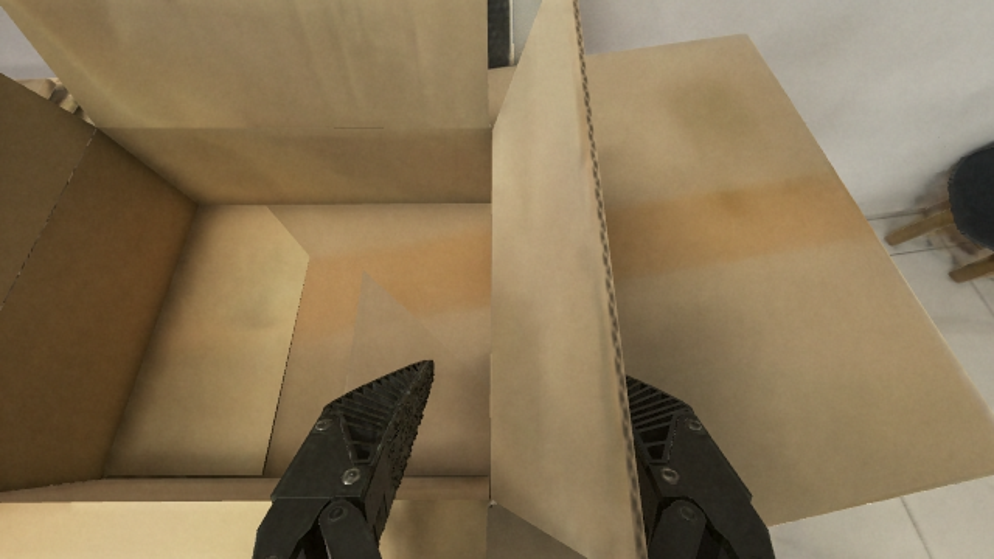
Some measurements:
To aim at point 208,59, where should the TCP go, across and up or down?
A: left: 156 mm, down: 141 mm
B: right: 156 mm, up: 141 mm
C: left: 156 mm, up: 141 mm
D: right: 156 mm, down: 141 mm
C
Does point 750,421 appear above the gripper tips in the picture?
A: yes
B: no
B
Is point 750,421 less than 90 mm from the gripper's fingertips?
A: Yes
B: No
B
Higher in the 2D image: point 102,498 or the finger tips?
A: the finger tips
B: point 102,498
A
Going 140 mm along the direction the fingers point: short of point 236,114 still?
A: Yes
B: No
B
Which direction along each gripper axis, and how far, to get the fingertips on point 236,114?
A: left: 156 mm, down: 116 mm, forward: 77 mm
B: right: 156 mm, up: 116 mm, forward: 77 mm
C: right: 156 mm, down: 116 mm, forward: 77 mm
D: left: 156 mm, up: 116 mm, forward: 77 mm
D
